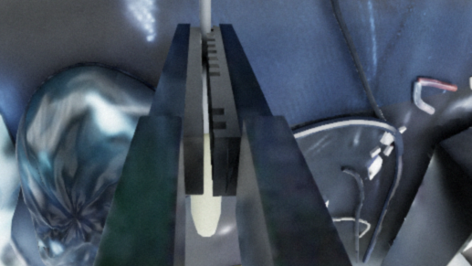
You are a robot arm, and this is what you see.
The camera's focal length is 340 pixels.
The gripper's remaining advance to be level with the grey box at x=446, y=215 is 3.8 centimetres.
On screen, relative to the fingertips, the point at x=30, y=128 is lower.
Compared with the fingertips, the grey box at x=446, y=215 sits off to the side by 18.7 centimetres right.
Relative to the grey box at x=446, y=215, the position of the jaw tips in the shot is higher.
